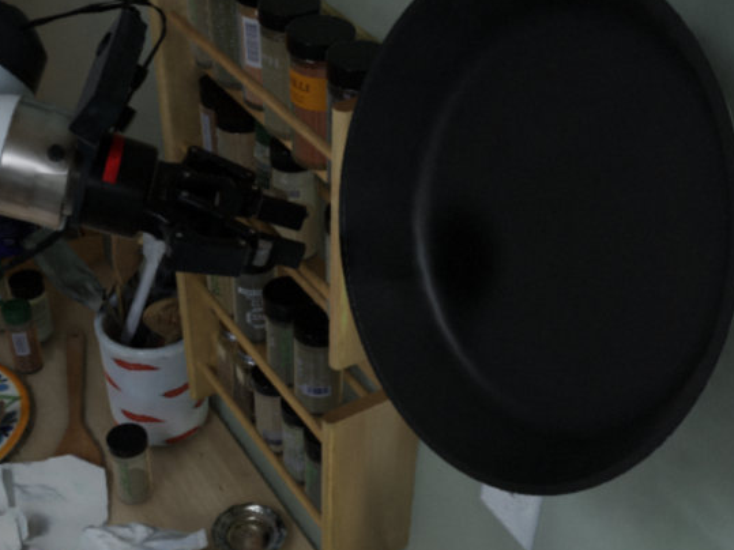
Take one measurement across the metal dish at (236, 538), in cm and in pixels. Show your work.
Physical size ~ 9.3 cm
Opposite edges: (211, 531), (285, 531)
Size in pixels = 285 - 211 = 74 px
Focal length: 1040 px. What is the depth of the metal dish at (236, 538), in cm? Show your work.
Depth = focal length * physical size / size in pixels = 1040 * 9.3 / 74 = 130.7 cm
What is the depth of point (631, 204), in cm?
51.0
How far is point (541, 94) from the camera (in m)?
0.545
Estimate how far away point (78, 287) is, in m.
1.336
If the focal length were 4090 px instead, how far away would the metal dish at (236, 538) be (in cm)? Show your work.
Depth = focal length * physical size / size in pixels = 4090 * 9.3 / 74 = 514.0 cm
